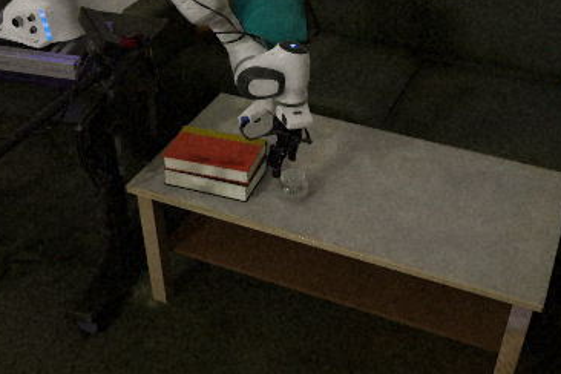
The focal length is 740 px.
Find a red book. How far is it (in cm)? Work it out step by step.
Pixel: (187, 158)
Opposite edges: (170, 145), (260, 162)
Size in pixels = √((260 − 170)² + (162 − 145)²) = 92 px
Physical size ≈ 24.9 cm
Distance = focal length × physical size ÷ size in pixels = 740 × 24.9 ÷ 92 = 200.3 cm
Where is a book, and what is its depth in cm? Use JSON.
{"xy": [196, 180], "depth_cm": 196.8}
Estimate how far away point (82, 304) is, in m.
2.137
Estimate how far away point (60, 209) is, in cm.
263.2
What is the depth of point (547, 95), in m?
2.498
